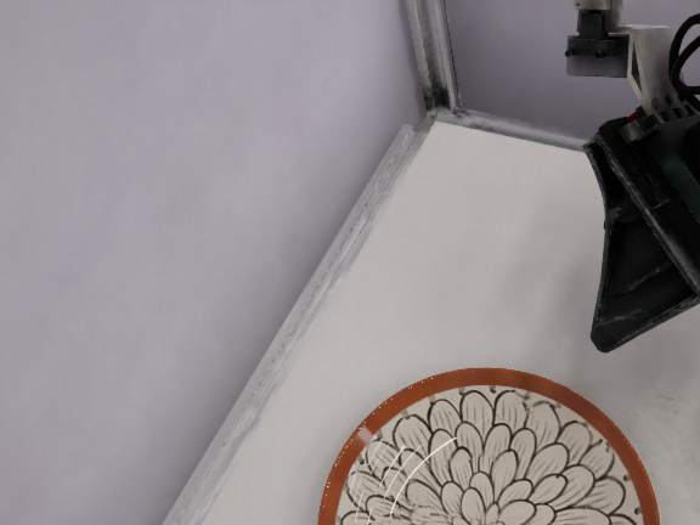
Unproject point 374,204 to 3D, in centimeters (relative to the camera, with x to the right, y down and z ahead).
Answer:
(2.3, -5.2, 77.2)

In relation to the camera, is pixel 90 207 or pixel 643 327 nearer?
pixel 643 327

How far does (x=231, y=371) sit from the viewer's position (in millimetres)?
675

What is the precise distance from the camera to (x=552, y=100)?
78.6 cm

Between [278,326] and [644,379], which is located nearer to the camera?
[644,379]

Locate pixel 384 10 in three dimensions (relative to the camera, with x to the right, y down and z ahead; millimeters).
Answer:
(30, -218, 741)

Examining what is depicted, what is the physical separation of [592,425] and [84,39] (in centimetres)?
37.6

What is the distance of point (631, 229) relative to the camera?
1.476ft

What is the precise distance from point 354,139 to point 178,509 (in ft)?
1.112

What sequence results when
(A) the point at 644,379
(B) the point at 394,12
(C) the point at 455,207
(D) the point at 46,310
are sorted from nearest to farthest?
1. (D) the point at 46,310
2. (A) the point at 644,379
3. (C) the point at 455,207
4. (B) the point at 394,12

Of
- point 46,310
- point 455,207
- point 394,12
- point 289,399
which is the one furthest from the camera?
point 394,12

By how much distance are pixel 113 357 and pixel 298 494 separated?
156 mm

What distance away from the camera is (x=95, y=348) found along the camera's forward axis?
53.0 centimetres

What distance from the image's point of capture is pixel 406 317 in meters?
0.653

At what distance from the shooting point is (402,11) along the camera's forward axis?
0.771 meters

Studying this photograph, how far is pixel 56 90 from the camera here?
0.452 metres

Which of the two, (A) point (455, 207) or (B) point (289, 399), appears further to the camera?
(A) point (455, 207)

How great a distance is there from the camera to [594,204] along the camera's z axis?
0.676 metres

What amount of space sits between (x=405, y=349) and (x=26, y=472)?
0.270 meters

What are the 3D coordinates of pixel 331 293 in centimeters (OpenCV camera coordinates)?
(-1.6, 2.6, 71.3)

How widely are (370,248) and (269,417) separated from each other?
0.162 m

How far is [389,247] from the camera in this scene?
69.7 cm

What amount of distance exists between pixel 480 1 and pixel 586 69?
0.961 ft
